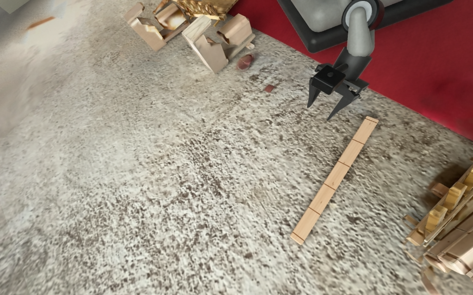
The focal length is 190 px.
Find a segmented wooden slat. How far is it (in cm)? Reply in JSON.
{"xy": [301, 237], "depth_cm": 48.2}
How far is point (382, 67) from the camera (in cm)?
64.1
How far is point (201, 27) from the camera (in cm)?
69.8
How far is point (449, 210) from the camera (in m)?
0.40
